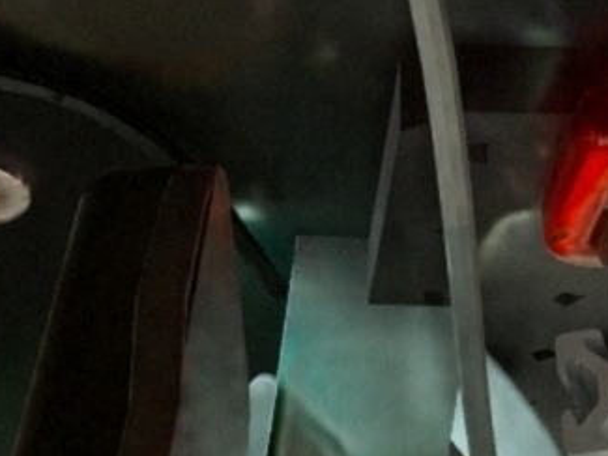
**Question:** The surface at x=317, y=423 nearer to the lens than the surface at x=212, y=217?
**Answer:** No.

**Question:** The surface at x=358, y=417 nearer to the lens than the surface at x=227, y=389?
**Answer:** No.

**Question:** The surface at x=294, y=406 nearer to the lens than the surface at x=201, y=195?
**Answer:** No.

